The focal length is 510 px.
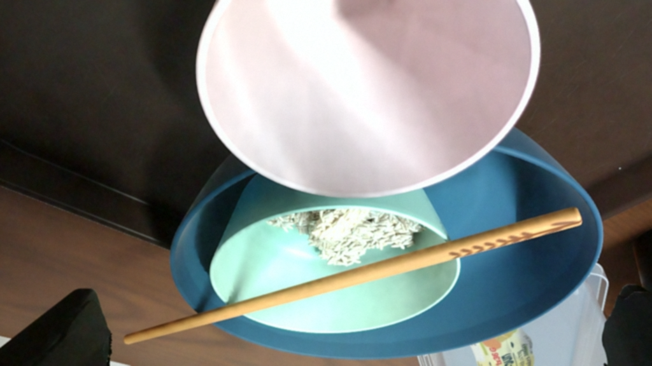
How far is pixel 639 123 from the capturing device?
24.1 centimetres

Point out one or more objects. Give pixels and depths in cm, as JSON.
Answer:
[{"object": "wooden chopstick", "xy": [499, 237], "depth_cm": 20.9}]

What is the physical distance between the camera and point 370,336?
33.1 centimetres

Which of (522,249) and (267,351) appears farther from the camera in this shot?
(267,351)

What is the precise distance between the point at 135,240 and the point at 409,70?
0.226 meters

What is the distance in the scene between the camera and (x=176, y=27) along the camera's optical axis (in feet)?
0.647

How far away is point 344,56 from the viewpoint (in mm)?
174

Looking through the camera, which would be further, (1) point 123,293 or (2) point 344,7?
(1) point 123,293

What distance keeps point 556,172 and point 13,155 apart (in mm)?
243

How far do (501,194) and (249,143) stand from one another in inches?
7.10

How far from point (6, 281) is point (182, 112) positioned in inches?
8.94

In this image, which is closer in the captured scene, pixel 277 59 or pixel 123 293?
pixel 277 59

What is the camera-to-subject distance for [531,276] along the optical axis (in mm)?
285

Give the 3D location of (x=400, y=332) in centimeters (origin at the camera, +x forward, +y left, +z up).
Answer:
(33.0, -4.8, -9.7)

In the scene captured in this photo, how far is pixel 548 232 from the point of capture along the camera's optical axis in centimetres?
20.4

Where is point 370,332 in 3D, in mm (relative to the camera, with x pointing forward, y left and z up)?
(332, -29, -97)

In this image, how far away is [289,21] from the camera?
172 millimetres

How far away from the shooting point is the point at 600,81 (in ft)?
0.725
